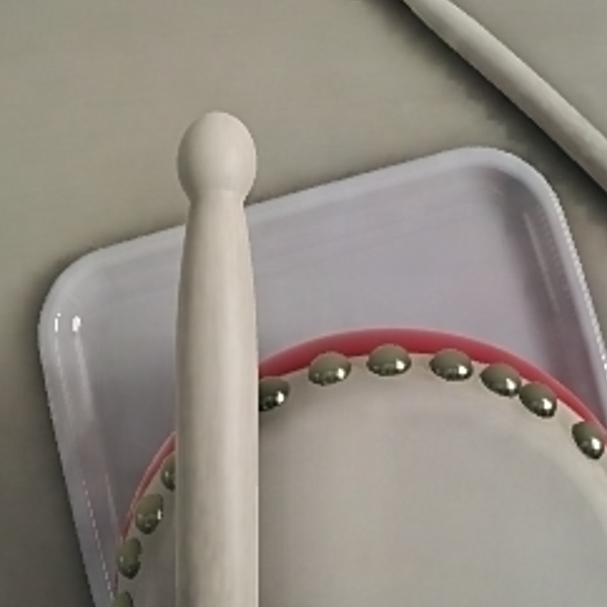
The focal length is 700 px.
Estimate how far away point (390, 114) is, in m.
0.26
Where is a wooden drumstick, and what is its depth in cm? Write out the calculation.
Location: (211, 322)
Opposite edges: (176, 490), (258, 490)
Span in the image = 258 - 176 = 82 px
Actual span ≈ 1.4 cm
Depth = focal length * actual span / span in the image = 700 * 1.4 / 82 = 12.0 cm
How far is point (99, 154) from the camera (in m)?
0.28
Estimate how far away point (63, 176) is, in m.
0.28
